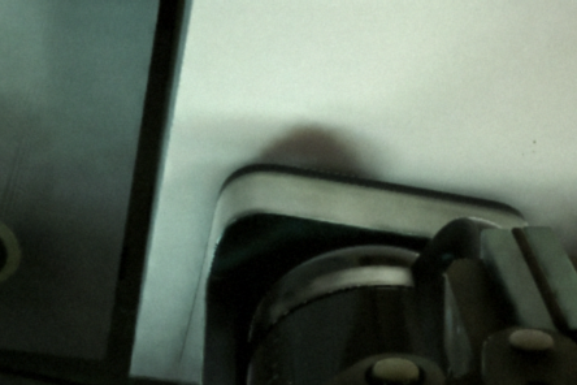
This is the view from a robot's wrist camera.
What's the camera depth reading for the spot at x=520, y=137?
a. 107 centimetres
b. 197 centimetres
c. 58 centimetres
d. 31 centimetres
c. 58 centimetres
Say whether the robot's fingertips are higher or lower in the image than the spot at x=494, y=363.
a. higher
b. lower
a. higher
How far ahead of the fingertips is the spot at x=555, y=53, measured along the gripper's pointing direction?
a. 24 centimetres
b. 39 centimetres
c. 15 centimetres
b. 39 centimetres
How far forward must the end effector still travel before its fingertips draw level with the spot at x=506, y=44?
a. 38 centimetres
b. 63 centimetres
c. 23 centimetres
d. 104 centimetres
a. 38 centimetres
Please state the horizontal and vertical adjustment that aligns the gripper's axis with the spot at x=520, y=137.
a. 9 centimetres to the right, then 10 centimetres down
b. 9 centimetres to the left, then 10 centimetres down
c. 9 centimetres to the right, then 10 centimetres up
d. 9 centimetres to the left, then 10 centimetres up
a. 9 centimetres to the right, then 10 centimetres down
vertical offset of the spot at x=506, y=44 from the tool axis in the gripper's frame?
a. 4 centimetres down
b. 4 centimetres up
a. 4 centimetres down
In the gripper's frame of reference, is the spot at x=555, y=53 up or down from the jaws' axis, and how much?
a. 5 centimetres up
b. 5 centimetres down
b. 5 centimetres down
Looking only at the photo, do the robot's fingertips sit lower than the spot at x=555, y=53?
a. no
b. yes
b. yes
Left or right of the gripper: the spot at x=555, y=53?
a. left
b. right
b. right
